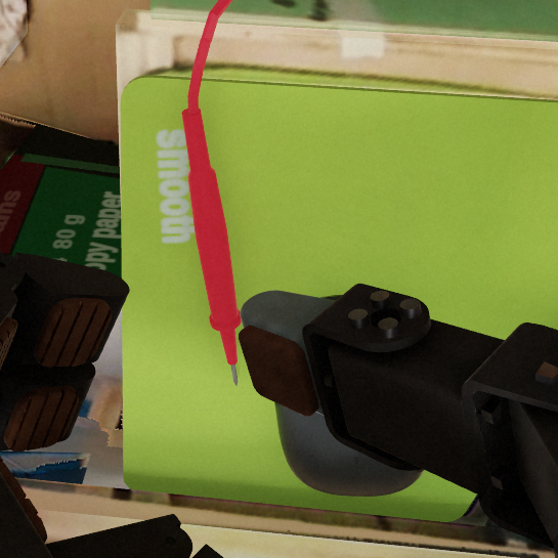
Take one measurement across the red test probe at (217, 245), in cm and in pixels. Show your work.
Real size: about 1.1 cm
Edge pixels: (197, 249), (229, 244)
Size in the image = sqrt((229 - 197)^2 + (249 - 244)^2) = 32 px
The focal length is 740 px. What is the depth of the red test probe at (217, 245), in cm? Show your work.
Depth = focal length * real size / size in the image = 740 * 1.1 / 32 = 25.4 cm
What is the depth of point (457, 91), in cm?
21.9
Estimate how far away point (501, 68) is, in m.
0.213
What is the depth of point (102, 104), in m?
0.513
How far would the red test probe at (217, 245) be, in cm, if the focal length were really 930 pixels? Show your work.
Depth = focal length * real size / size in the image = 930 * 1.1 / 32 = 32.0 cm
